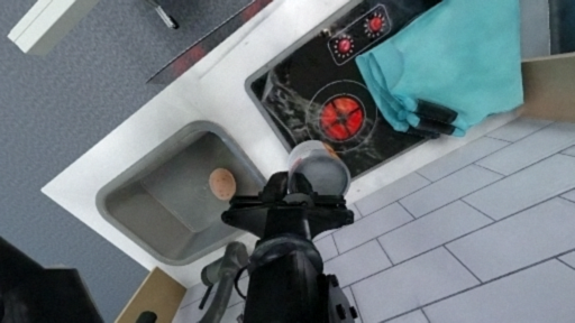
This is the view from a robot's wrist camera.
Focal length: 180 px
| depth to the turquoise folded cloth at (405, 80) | 203 millimeters |
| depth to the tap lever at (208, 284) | 283 millimeters |
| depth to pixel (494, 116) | 241 millimeters |
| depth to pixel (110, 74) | 773 millimeters |
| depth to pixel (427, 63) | 198 millimeters |
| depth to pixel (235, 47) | 204 millimeters |
